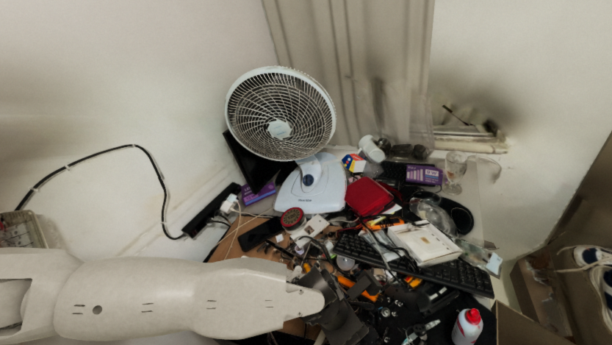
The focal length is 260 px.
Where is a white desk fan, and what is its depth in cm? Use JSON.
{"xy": [284, 123], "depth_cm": 74.3}
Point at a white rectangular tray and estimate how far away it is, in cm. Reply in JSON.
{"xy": [429, 240], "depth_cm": 78.4}
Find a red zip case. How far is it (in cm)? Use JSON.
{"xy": [355, 196], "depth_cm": 91.7}
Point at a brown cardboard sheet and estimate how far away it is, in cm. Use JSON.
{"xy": [271, 256], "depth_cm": 85.1}
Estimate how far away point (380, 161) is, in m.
1.15
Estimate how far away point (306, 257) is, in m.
0.81
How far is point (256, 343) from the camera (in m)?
0.66
